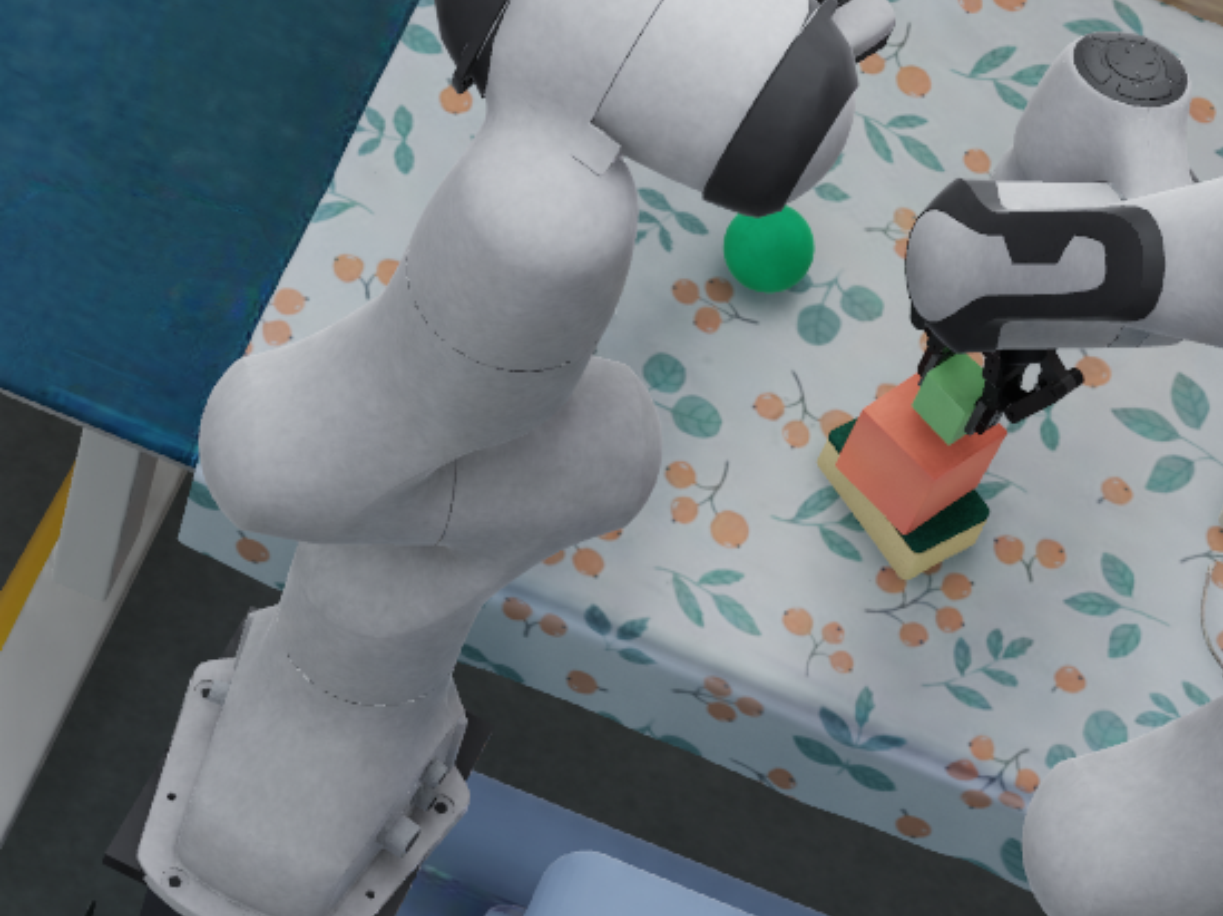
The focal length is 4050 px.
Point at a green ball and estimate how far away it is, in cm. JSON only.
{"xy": [785, 255], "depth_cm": 274.5}
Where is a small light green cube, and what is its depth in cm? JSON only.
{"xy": [950, 402], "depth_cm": 258.8}
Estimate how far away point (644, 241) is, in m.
2.79
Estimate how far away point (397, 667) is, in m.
2.33
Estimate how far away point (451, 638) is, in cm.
232.5
